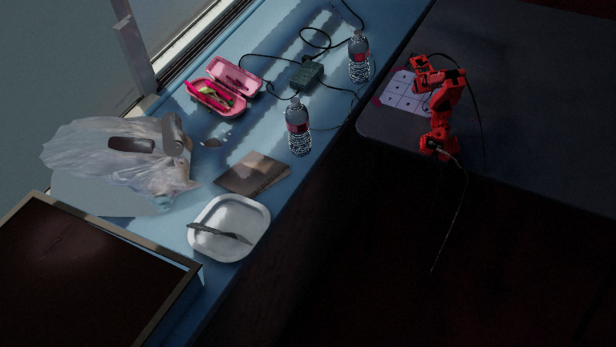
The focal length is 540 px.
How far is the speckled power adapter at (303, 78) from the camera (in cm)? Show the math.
True span ≈ 12.8 cm
Edges: (294, 89), (319, 62)
Apparent span = sqrt((319 - 294)^2 + (89 - 62)^2) = 37 px
Distance from the camera = focal length * true span / apparent span = 540 * 12.8 / 37 = 186.8 cm
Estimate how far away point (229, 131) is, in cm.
168.6
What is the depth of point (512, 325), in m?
1.902
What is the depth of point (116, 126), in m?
1.578
